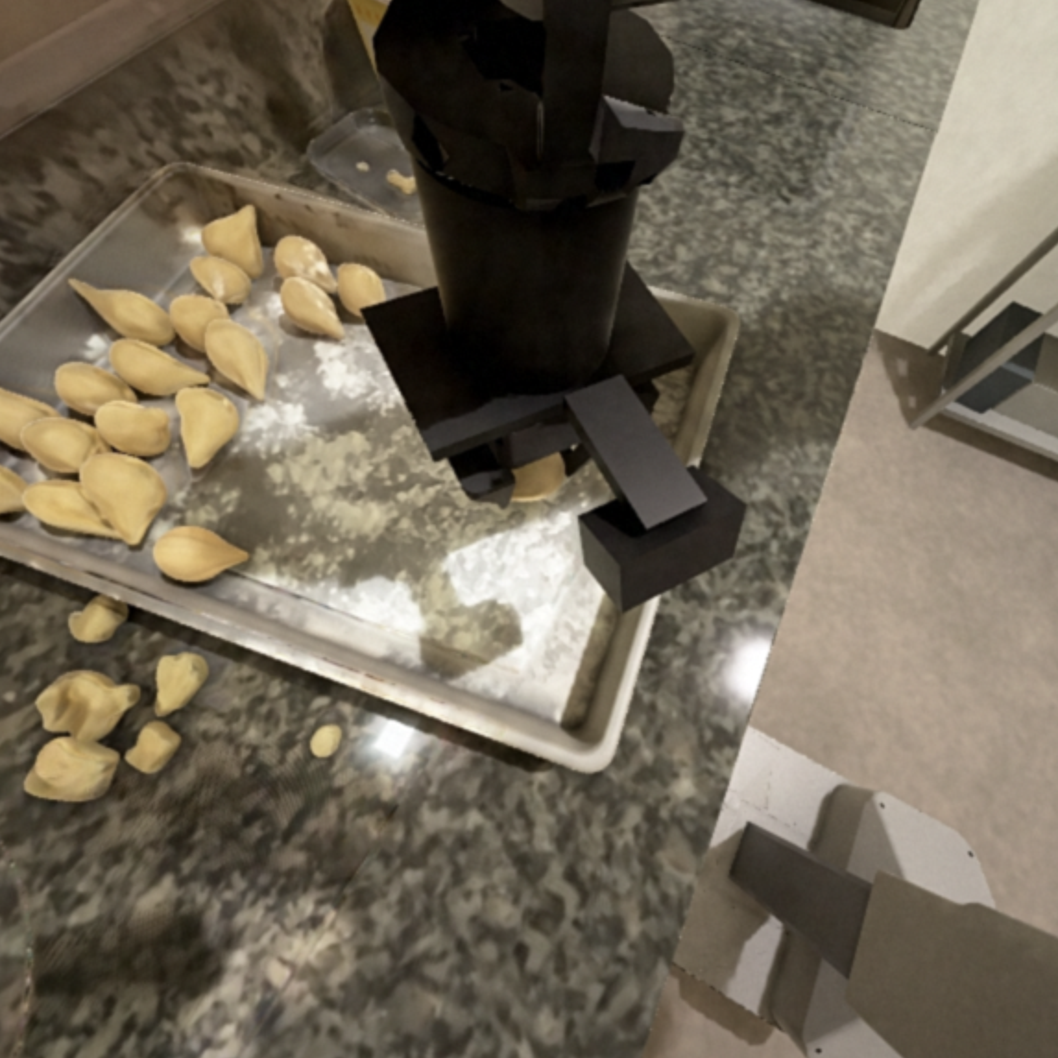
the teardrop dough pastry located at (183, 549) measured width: 2.8 centimeters
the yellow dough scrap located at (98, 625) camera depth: 21.8 centimeters
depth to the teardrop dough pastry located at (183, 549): 21.4 centimeters
